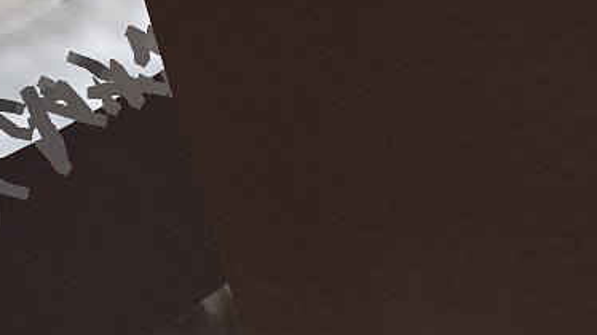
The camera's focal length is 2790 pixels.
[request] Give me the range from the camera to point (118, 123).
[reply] 77.7 cm
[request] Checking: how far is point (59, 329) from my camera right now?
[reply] 78.7 cm
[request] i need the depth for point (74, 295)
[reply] 78.6 cm
